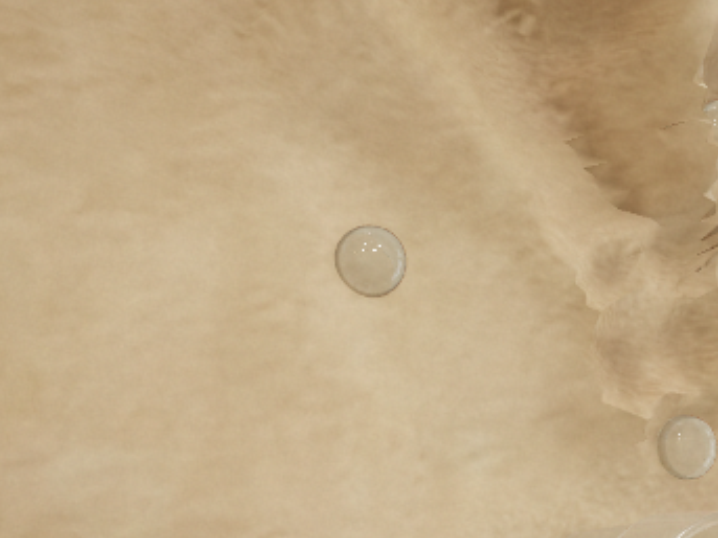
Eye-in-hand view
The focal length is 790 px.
The breadth of the glass pebble @ (382,264) is about 0.017 meters.
From where the picture was taken, the glass pebble @ (382,264) is about 0.192 meters away.
